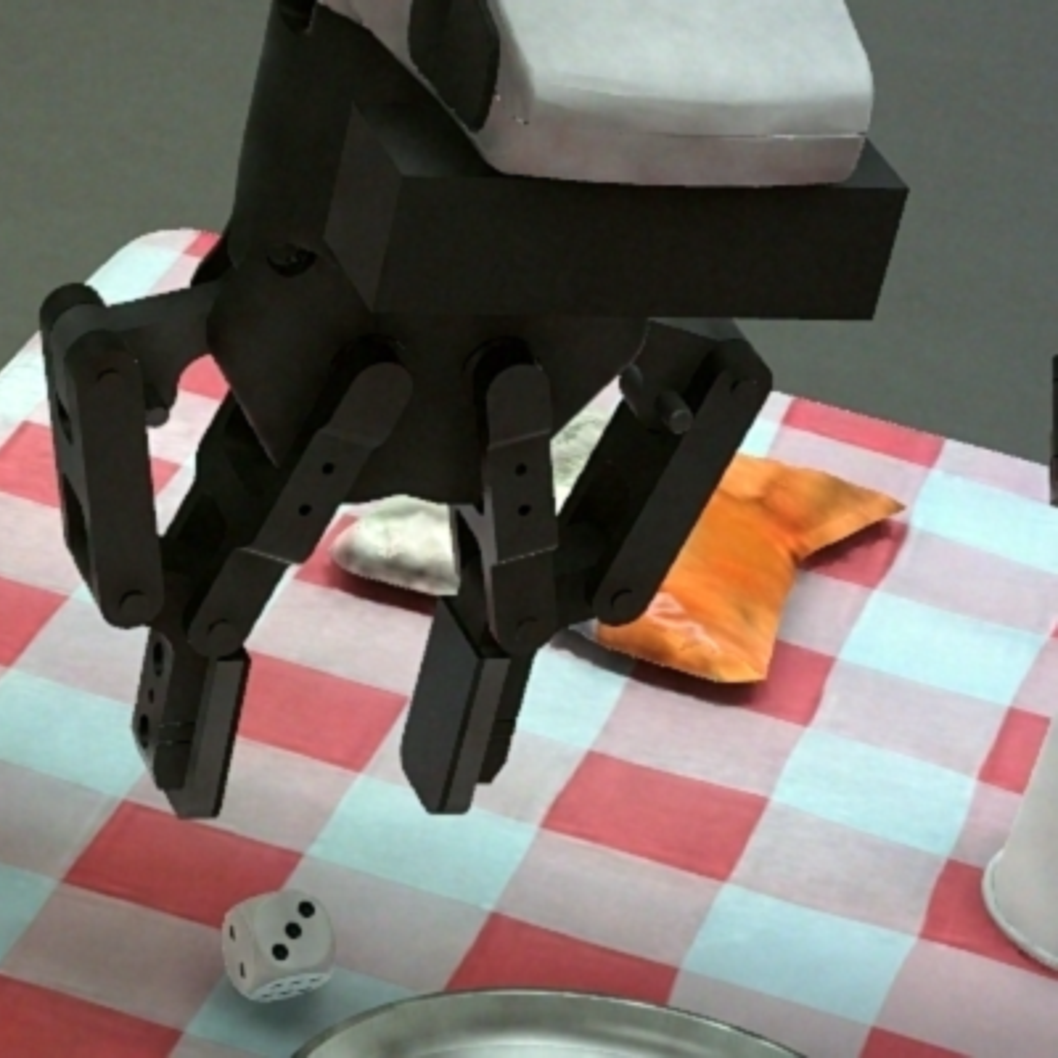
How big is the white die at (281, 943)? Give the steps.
True size ~ 2.3 cm
Edges: (225, 958), (333, 931)
Apparent size = sqrt((333 - 225)**2 + (958 - 931)**2) = 111 px
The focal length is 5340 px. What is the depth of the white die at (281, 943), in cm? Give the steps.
Distance = focal length * true size / apparent size = 5340 * 2.3 / 111 = 110.6 cm
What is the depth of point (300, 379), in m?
0.945
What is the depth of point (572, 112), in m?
0.840
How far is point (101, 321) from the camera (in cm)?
93.7
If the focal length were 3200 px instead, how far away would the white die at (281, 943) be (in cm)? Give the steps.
Distance = focal length * true size / apparent size = 3200 * 2.3 / 111 = 66.3 cm
